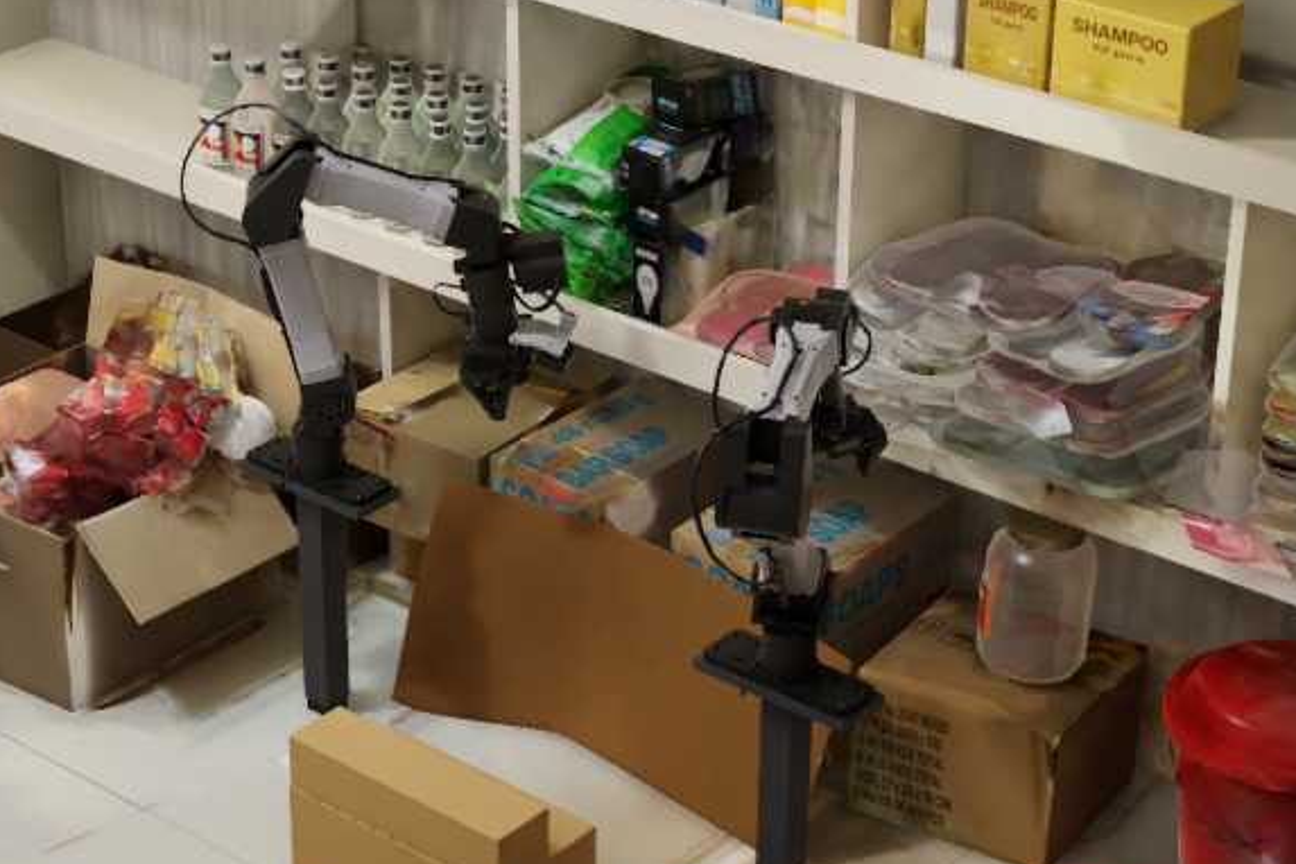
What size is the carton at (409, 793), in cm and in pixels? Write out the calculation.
Real span ≈ 34.7 cm
Edge pixels: (289, 735), (547, 861)
Span in pixels = √((547 − 289)² + (861 − 735)²) = 287 px
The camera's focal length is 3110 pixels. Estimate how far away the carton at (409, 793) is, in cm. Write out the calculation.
Distance = focal length × real span ÷ span in pixels = 3110 × 34.7 ÷ 287 = 376.0 cm
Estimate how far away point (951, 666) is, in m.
3.815
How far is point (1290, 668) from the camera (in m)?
3.632
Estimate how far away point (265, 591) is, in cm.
431.1
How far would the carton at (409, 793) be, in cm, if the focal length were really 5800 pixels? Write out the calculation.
Distance = focal length × real span ÷ span in pixels = 5800 × 34.7 ÷ 287 = 701.3 cm
